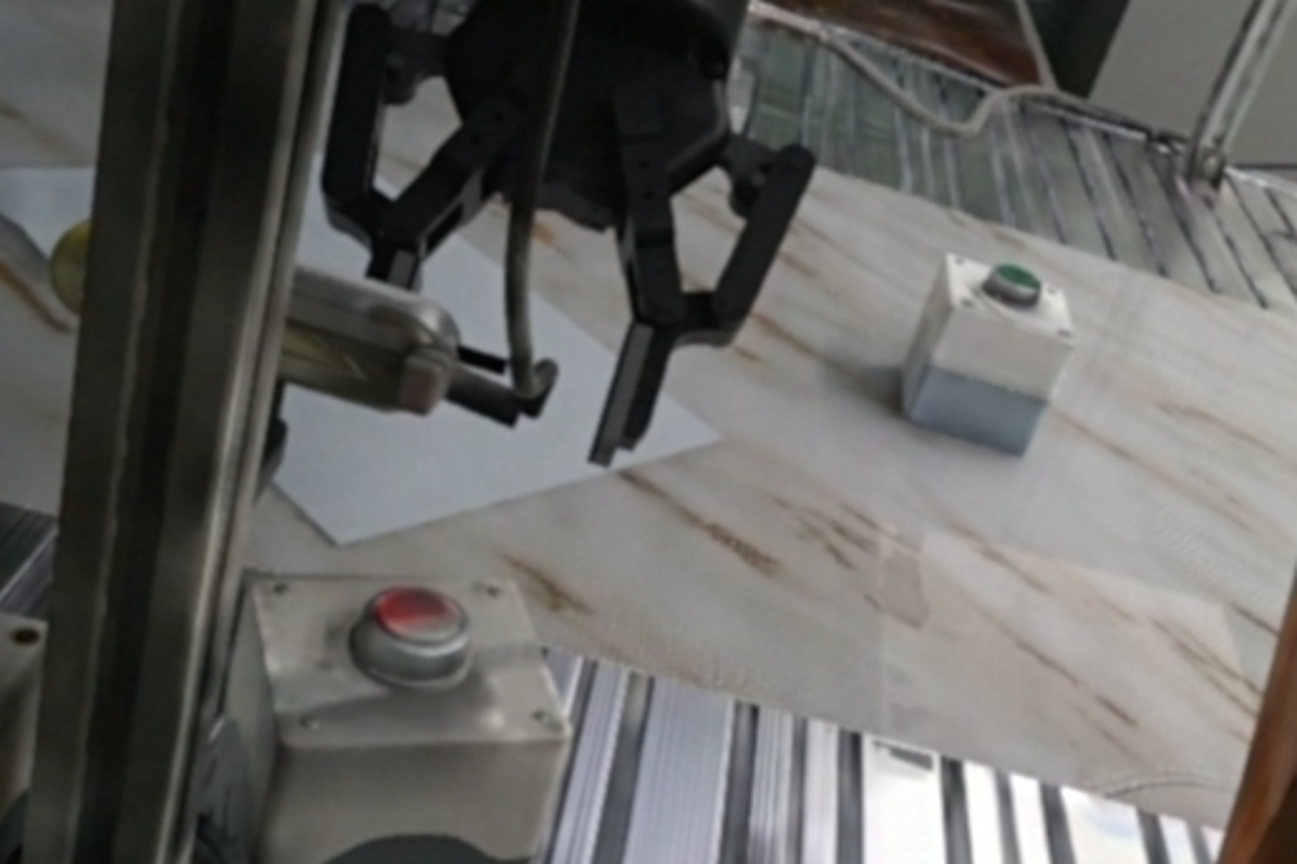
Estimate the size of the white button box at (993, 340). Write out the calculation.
Physical size ≈ 9.2 cm
Endpoints: (958, 437), (1020, 267)
Size in pixels = √((1020 − 958)² + (437 − 267)²) = 181 px
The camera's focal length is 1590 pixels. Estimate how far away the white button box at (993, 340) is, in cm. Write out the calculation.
Depth = focal length × physical size ÷ size in pixels = 1590 × 9.2 ÷ 181 = 80.8 cm
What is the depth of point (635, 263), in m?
0.443
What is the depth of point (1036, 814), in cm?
58.7
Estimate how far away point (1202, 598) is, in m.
0.768
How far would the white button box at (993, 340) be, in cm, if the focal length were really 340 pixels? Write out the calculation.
Depth = focal length × physical size ÷ size in pixels = 340 × 9.2 ÷ 181 = 17.3 cm
